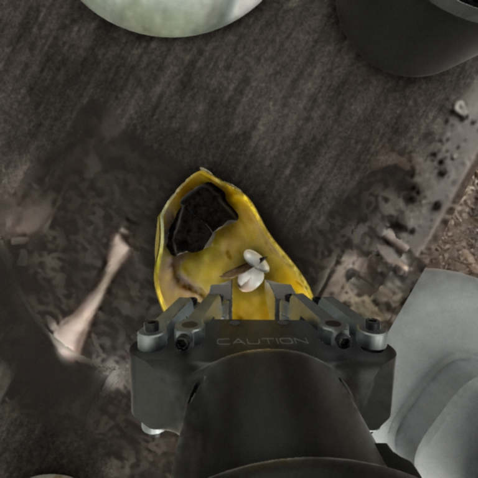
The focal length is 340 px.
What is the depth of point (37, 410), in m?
0.242
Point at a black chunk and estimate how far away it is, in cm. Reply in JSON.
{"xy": [218, 210], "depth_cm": 21.9}
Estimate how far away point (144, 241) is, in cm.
24.0
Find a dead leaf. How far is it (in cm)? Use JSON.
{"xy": [231, 272], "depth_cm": 23.4}
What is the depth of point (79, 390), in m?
0.242
